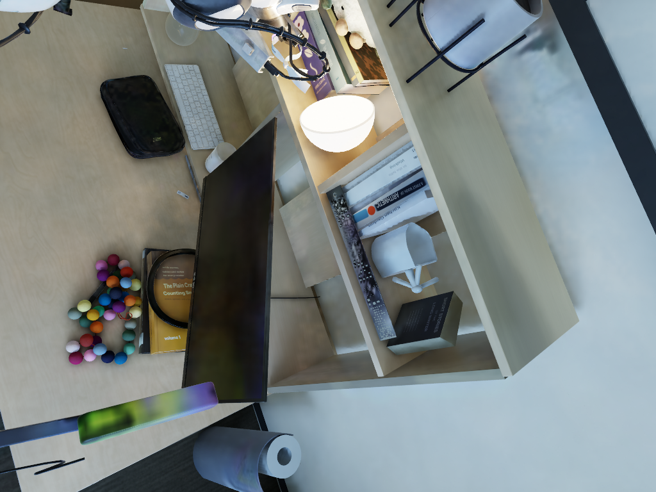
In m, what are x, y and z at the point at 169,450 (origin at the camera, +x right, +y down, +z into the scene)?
(-0.620, 0.798, 1.677)

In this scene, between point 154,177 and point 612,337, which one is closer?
point 612,337

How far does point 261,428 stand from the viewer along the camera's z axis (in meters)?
1.892

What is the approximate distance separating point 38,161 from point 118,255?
28.7 centimetres

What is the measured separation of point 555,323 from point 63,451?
99.6 centimetres

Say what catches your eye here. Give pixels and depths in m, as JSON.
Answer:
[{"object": "white glowing lamp", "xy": [333, 122], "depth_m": 0.815}, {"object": "black case", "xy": [147, 137], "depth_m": 1.157}, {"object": "plant pot", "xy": [485, 29], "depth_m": 0.577}, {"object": "black monitor", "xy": [230, 330], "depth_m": 0.803}, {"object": "long thin speckled slab", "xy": [353, 248], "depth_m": 0.846}]

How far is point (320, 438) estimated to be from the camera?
5.066ft

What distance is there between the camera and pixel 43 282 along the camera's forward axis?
0.962 meters

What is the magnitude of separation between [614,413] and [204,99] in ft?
4.226

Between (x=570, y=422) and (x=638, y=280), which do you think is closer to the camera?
(x=638, y=280)

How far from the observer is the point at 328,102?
87.9cm

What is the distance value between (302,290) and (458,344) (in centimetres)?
58.3

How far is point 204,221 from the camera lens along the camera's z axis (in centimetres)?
101.9

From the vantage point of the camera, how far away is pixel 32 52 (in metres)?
1.090

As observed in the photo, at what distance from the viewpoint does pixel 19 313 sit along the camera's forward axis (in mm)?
920

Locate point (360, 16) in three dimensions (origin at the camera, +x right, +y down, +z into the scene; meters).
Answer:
(0.062, -0.429, 0.803)

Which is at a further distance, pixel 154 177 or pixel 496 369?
pixel 154 177

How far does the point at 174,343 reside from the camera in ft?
3.329
